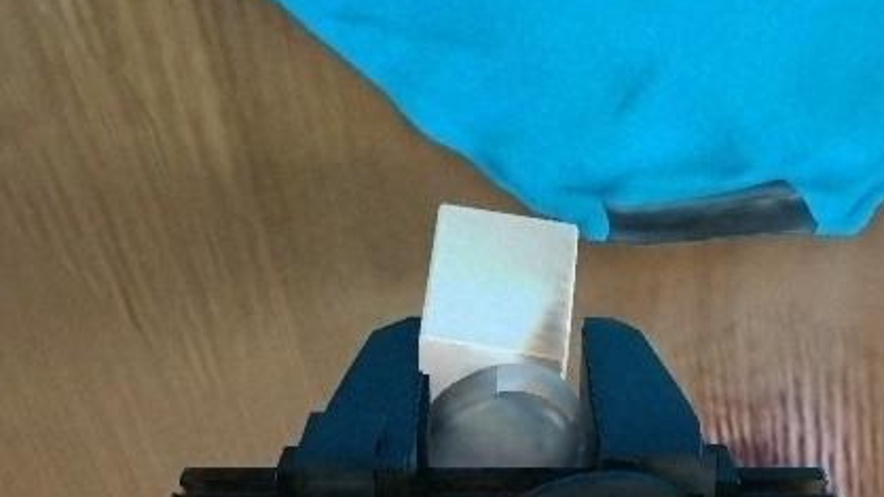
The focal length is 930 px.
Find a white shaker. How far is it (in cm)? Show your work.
Pixel: (502, 261)
Edge pixels: (425, 301), (570, 313)
Apparent size = sqrt((570 - 425)^2 + (313 - 301)^2) = 145 px
Actual size: about 2.7 cm
Distance from the camera = focal length * actual size / apparent size = 930 * 2.7 / 145 = 17.3 cm
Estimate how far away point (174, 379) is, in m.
0.26
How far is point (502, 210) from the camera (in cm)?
24.1
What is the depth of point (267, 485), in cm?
14.6
